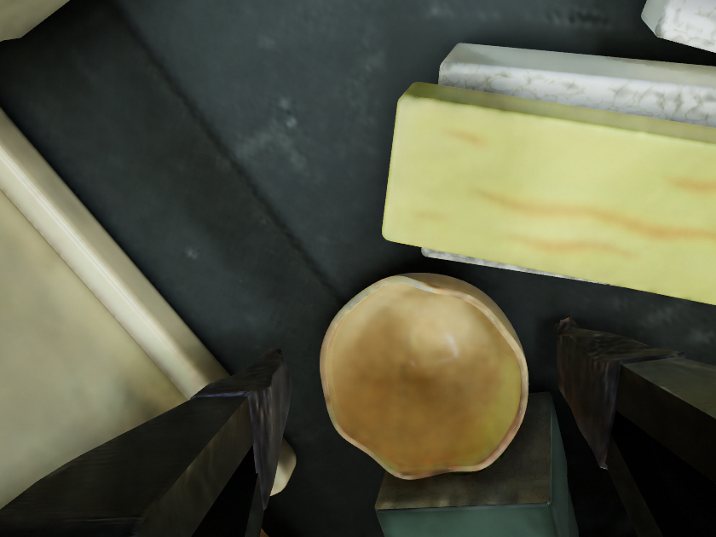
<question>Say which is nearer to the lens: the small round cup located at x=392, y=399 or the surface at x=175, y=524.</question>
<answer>the surface at x=175, y=524</answer>
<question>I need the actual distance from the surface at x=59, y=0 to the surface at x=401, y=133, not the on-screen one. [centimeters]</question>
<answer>approximately 8.2 centimeters</answer>
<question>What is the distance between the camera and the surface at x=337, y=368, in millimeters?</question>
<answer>approximately 152 millimeters</answer>
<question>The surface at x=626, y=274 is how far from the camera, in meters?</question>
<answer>approximately 0.109 meters</answer>
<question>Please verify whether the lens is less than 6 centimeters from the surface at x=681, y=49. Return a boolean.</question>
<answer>false</answer>
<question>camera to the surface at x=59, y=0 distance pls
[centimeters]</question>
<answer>approximately 14.1 centimeters</answer>
